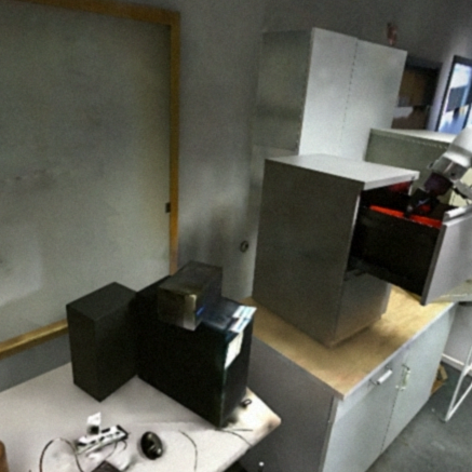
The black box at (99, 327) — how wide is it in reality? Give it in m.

Around 0.25 m

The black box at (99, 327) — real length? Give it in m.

Around 0.41 m

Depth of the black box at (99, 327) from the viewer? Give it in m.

Around 1.29 m

